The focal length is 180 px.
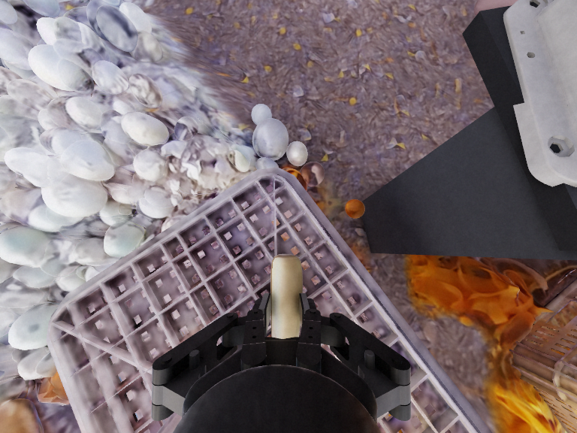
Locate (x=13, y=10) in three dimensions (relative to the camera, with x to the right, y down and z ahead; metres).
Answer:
(-0.668, -0.500, 0.439)

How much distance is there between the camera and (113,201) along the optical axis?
0.470m

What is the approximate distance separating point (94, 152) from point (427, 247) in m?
0.664

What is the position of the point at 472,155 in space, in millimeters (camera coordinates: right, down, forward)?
(197, -65, 193)

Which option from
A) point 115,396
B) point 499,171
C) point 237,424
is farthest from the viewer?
point 115,396

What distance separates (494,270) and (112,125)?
3.180 feet

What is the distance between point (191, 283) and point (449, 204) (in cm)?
33.6

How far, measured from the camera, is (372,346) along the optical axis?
0.105 m

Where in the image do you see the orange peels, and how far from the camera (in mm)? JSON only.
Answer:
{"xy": [506, 292], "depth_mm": 414}

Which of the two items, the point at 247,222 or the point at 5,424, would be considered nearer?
the point at 247,222

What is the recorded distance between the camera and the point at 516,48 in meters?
0.142

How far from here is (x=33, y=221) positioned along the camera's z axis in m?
0.415

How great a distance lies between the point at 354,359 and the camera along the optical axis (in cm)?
11.3

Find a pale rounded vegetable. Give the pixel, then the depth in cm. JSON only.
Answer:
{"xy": [63, 113], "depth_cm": 38.0}

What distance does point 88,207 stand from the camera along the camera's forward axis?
0.421 m

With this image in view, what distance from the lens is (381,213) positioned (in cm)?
40.2

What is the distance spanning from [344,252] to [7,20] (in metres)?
0.936

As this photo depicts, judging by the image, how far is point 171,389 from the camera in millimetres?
86

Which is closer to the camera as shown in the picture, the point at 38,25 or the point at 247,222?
the point at 247,222
